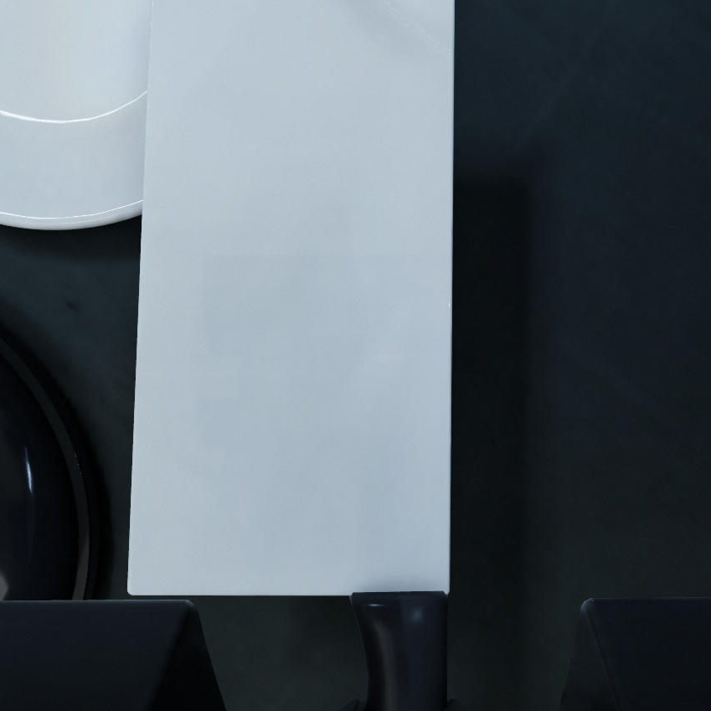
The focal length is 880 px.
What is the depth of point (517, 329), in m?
0.19
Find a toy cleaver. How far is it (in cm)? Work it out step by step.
Location: (307, 102)
Endpoints: (136, 348), (452, 356)
Apparent span = √((452 - 136)² + (356 - 348)²) = 316 px
Real span ≈ 4.9 cm
Distance from the camera = focal length × real span / apparent span = 880 × 4.9 / 316 = 13.6 cm
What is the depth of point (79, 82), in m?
0.18
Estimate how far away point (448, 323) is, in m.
0.14
